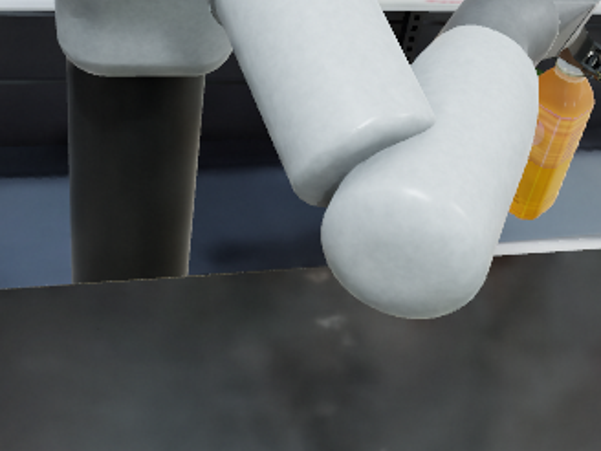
The distance between the lens and the spot at (339, 422) is 960 mm.
The distance between the lens and the spot at (217, 250) is 1976 mm.
The distance between the lens and the spot at (215, 338) is 1012 mm.
The distance between the lens and the spot at (118, 112) is 1015 mm.
The distance between the lens and the spot at (404, 261) is 506 mm.
The distance between the lens and the spot at (152, 406) is 951 mm.
